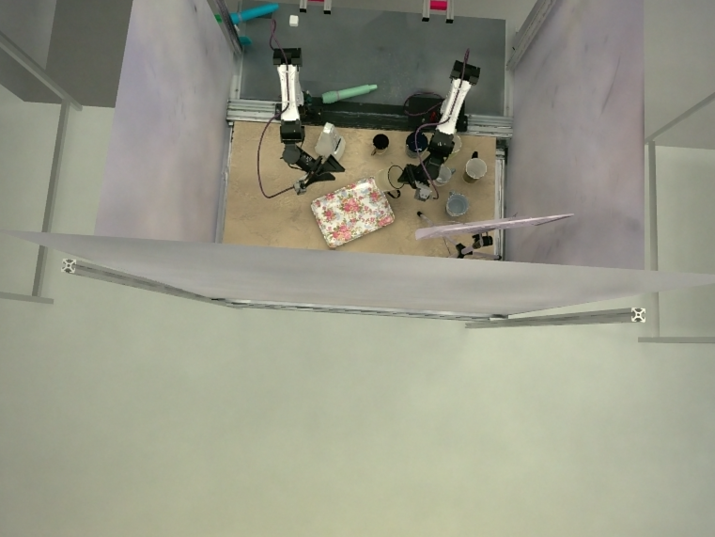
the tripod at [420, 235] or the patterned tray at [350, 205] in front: the tripod
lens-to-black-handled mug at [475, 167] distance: 2.07 meters
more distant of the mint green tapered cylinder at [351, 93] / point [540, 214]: the mint green tapered cylinder at [351, 93]
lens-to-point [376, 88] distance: 2.13 meters
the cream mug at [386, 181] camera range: 1.90 meters
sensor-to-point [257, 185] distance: 2.08 meters
